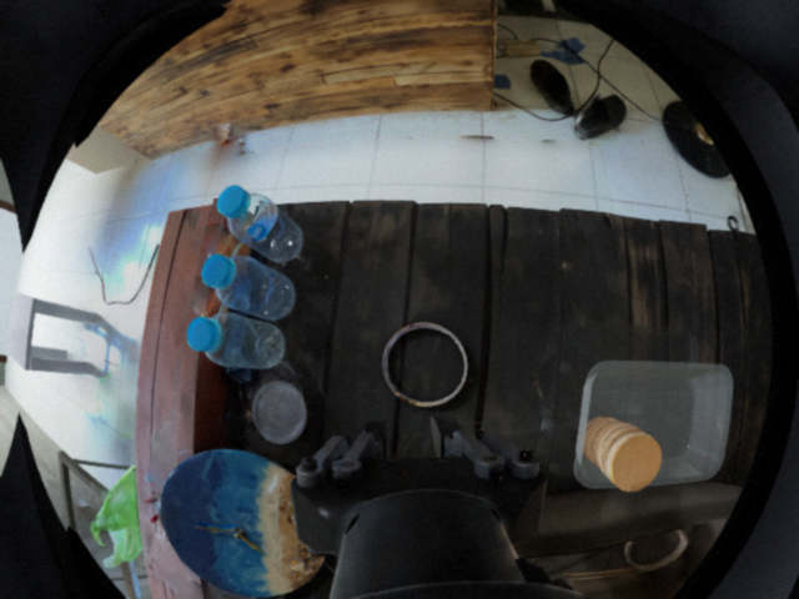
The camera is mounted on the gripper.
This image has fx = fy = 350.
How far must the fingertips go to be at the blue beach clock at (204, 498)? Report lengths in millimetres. 275 mm
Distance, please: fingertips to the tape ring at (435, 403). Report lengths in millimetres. 105 mm
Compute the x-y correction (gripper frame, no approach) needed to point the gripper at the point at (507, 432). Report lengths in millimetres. right by 102 mm; down by 49 mm
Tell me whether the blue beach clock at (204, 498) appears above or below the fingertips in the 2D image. below
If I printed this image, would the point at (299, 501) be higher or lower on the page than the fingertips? lower
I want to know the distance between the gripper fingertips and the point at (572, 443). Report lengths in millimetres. 199 mm
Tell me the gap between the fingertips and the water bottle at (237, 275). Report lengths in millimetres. 202 mm
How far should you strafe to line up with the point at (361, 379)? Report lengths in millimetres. left by 47 mm
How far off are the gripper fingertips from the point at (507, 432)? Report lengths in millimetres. 150 mm
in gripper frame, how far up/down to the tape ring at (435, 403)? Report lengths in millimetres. down by 15 mm
